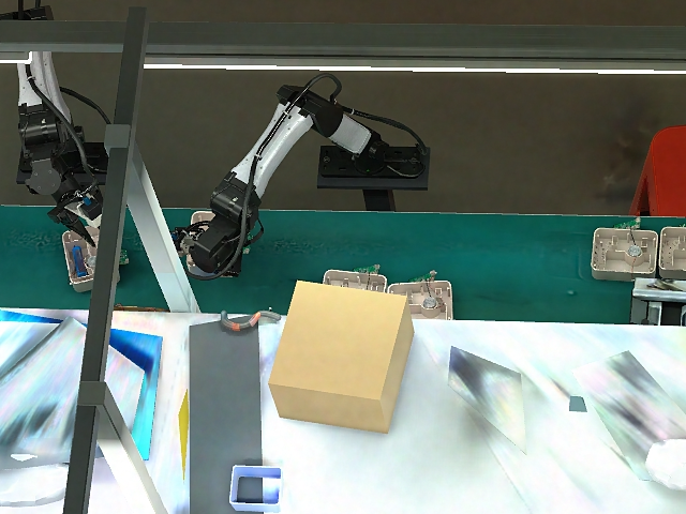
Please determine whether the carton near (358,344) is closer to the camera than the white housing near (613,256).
yes

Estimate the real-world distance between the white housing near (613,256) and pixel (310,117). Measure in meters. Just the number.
0.69

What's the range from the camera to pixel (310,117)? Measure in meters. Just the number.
4.85

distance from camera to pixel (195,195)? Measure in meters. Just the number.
6.14

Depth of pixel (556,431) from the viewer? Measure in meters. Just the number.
4.49

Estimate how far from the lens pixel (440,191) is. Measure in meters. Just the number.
6.07

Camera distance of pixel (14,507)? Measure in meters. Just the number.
4.53

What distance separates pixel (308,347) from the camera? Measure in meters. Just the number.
4.44

